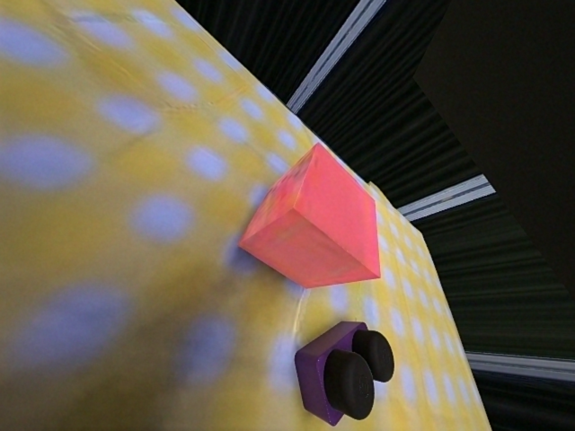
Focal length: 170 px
Give the 3D distance separating the spot at [360, 40] and the coral cube at [305, 231]. (in centimeters) Just the number.
Answer:
56.4
how far away is the coral cube at [305, 231] from the camera in this shot
(in centimeters) Just the number.
Answer:
8.6
am i right that the small purple brick at [363, 352] is further from camera than the spot at [360, 40]
Answer:
no
For the spot at [200, 218] and the spot at [458, 265], whose distance to the camera is larger?
Answer:
spot at [458, 265]
what's the real distance the small purple brick at [363, 352] to the spot at [335, 266]
(in centimeters) Just the number.
Answer:
6.6
5 cm: is the spot at [154, 236] farther than that from the camera?
Answer:
yes
Please compute the straight-line distance between the spot at [206, 218] and the spot at [458, 265]. (in centimeters) Just the number.
Answer:
68.6
What's the distance to the spot at [206, 218] from the camera position? (in centimeters) Just the number.
Answer:
11.5
